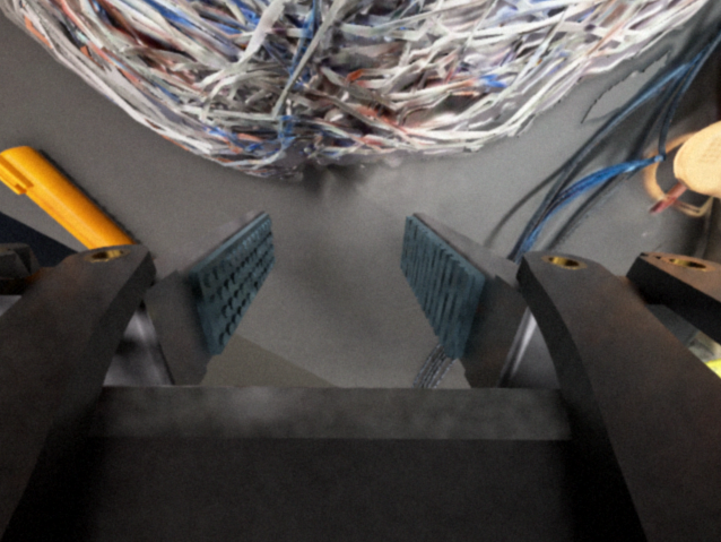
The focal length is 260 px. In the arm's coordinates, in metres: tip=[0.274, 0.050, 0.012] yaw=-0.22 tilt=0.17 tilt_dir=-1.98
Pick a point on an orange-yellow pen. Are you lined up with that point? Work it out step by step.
Orange-yellow pen: at (29, 179)
Going straight down, the gripper lands at: (343, 190)
Offset right in the image ≈ -0.178 m
Offset up in the image ≈ 0.008 m
Image right, in the arm's axes = (cos(yaw), sin(yaw)) = (cos(-0.22), sin(-0.22)) = (0.976, -0.218)
Image up, in the arm's axes = (-sin(yaw), cos(yaw)) = (0.218, 0.976)
Move = offset right * image right + offset up * image up = -0.178 * (0.976, -0.218) + 0.008 * (0.218, 0.976) = (-0.172, 0.047) m
Target = tip + move = (0.274, 0.050) + (-0.172, 0.047) = (0.102, 0.097) m
Distance to move = sqrt((-0.172)^2 + 0.047^2) = 0.178 m
Lined up (within 0.02 m)? 0.178 >= 0.02, so no
